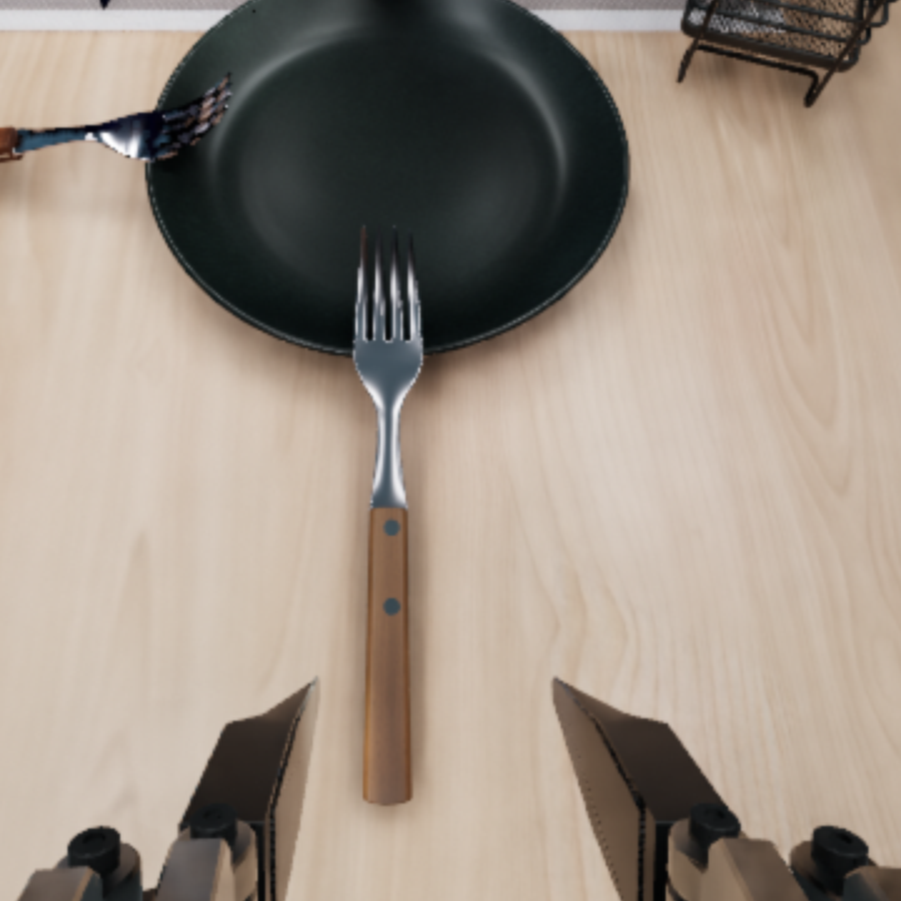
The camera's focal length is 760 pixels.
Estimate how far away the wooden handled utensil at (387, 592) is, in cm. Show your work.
Actual span ≈ 16.3 cm
Endpoints: (387, 340), (387, 805)
Span in the image = 805 - 340 = 465 px
Depth = focal length × actual span / span in the image = 760 × 16.3 / 465 = 26.6 cm
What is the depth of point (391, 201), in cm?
34.3
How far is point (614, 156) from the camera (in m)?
0.335
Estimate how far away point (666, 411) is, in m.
0.315
